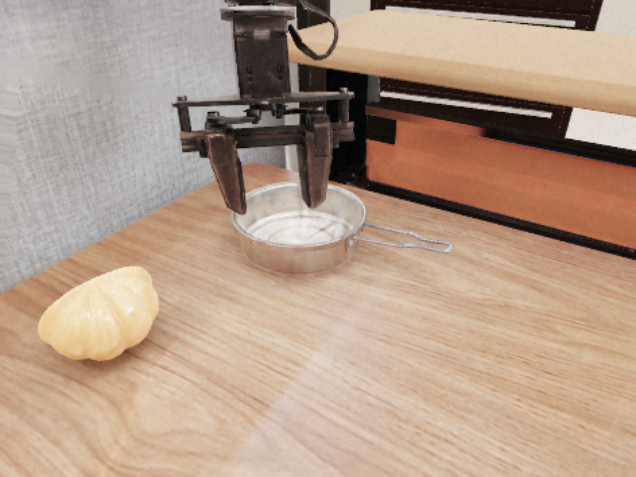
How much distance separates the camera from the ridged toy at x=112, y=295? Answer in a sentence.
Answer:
The camera depth at the ridged toy at x=112, y=295 is 26.7 cm.
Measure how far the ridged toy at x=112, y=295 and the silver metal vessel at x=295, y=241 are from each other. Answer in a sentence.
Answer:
The ridged toy at x=112, y=295 and the silver metal vessel at x=295, y=241 sit about 15.4 cm from each other.
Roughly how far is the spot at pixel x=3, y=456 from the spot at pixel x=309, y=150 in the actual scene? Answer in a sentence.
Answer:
The Euclidean distance from the spot at pixel x=3, y=456 to the spot at pixel x=309, y=150 measures 21.6 cm.
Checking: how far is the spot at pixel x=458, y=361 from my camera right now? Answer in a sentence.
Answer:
Measured from the camera, the spot at pixel x=458, y=361 is 27.8 cm away.
